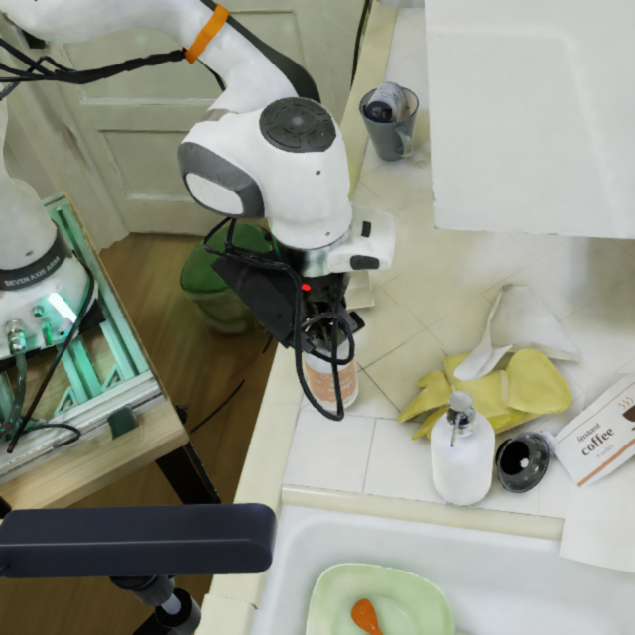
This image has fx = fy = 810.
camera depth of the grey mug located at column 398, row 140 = 136.0cm
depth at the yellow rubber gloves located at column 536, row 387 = 106.0cm
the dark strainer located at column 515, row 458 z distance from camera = 102.1cm
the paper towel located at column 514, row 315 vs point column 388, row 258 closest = point column 388, row 258
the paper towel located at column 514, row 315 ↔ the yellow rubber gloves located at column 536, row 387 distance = 15.5cm
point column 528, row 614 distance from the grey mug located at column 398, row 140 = 76.1cm
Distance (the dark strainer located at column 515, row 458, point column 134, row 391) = 54.8cm
